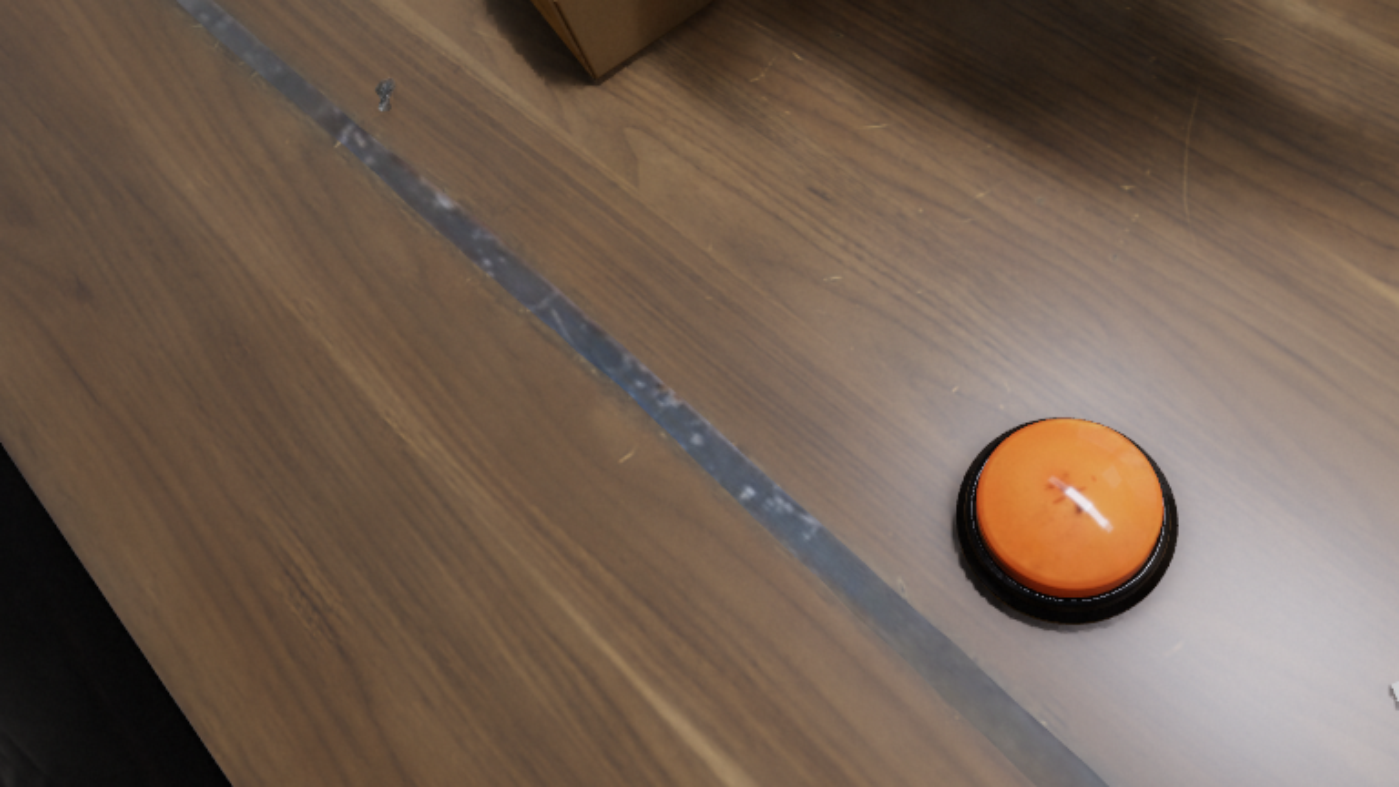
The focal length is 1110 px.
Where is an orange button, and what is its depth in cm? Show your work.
Pixel: (1101, 520)
Edges: (956, 521), (1178, 521)
Size in the image = 1178 − 956 = 222 px
Actual size ≈ 8.9 cm
Depth = focal length × actual size ÷ size in the image = 1110 × 8.9 ÷ 222 = 44.5 cm
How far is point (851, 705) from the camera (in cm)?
47.1
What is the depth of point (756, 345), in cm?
54.4
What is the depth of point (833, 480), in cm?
50.9
